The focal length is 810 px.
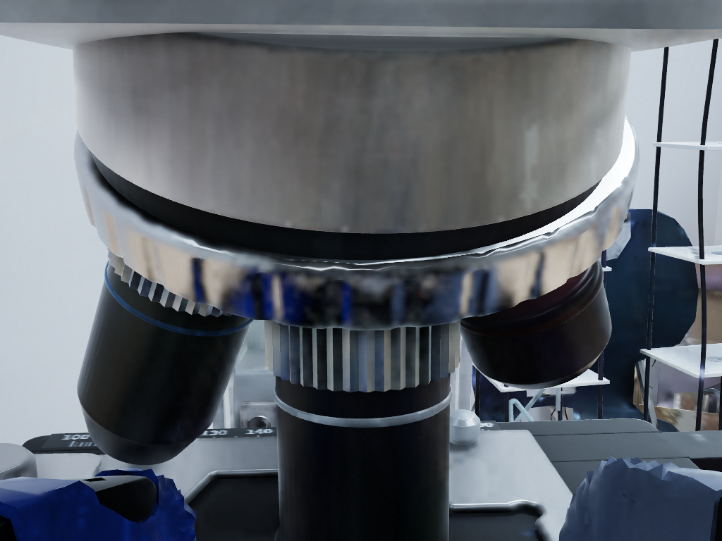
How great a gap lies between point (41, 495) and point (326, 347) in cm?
3.4

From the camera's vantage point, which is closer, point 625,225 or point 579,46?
point 579,46

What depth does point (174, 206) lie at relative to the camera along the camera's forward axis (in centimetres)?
8.3

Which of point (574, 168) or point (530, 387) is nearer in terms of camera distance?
point (574, 168)

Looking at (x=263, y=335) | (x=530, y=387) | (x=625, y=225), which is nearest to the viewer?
(x=530, y=387)

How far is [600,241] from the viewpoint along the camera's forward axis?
0.299 feet

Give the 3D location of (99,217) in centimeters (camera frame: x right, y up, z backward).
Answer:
(-3.0, 0.6, -9.2)

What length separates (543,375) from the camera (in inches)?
4.68

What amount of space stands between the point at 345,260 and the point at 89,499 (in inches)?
1.24

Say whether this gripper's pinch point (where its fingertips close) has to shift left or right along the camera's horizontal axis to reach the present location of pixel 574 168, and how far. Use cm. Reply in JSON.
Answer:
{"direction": "right", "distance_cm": 2.0}

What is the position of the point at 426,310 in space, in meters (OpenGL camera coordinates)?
(0.007, -0.004, -0.082)

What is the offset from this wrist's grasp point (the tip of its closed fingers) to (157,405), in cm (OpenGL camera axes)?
(-3.2, 0.9, -2.1)

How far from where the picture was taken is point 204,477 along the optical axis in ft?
0.508

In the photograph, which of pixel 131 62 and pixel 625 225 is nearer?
pixel 131 62

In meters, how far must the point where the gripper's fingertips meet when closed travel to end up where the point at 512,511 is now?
0.057

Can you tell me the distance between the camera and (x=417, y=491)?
93 mm

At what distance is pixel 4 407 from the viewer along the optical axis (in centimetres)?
97.1

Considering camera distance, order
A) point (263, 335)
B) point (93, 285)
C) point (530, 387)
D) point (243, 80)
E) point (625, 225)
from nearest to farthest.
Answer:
point (243, 80)
point (530, 387)
point (263, 335)
point (93, 285)
point (625, 225)

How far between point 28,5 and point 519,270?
0.168 feet

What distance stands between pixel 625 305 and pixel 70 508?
138.7 cm

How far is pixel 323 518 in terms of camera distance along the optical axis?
0.093m

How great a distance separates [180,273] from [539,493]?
0.091m

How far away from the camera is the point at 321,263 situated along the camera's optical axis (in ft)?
0.260

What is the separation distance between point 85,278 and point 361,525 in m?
0.992

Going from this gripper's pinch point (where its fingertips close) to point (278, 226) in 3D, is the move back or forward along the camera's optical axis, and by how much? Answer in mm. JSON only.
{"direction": "back", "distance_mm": 19}

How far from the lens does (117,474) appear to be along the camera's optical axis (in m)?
0.080

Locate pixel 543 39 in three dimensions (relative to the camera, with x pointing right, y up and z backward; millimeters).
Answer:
(16, 21, -73)
